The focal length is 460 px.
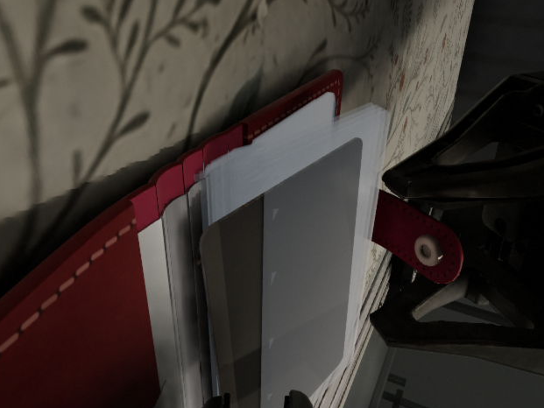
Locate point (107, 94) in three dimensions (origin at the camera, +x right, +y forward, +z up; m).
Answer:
(-0.023, 0.065, 0.016)

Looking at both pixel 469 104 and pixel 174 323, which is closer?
pixel 174 323

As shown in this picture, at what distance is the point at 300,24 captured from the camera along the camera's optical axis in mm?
121

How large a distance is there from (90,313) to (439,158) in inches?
4.89

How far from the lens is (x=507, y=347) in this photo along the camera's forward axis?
169 millimetres

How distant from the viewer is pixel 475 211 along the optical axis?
47.2 centimetres

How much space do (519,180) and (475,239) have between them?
0.364m

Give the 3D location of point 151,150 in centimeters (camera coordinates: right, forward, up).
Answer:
(-2.0, 7.7, 0.9)

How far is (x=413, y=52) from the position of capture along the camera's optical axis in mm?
290

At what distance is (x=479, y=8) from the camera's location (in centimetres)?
66.8

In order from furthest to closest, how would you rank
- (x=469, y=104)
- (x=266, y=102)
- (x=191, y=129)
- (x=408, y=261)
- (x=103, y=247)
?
(x=469, y=104) → (x=408, y=261) → (x=266, y=102) → (x=191, y=129) → (x=103, y=247)

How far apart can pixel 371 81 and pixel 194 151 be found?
0.474 ft

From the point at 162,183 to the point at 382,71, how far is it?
17.3 cm

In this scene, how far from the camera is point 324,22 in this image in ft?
0.446

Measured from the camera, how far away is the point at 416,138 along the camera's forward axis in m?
0.405

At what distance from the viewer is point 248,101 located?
0.104 m

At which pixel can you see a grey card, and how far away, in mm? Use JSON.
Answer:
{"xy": [227, 249], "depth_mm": 89}

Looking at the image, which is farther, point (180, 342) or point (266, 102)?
point (266, 102)
